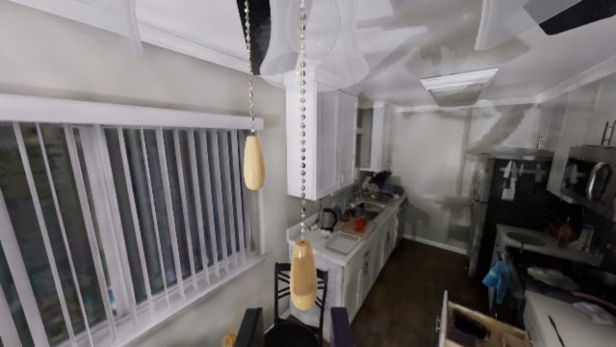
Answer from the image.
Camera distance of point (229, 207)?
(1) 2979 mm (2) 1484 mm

2

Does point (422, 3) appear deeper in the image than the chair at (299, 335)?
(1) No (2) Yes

1

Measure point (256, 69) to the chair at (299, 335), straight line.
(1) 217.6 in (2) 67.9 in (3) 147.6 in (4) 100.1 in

2

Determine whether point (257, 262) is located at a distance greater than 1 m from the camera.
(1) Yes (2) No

1

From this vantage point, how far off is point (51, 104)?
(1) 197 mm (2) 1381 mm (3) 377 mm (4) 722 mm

4

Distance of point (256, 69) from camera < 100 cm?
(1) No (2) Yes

2

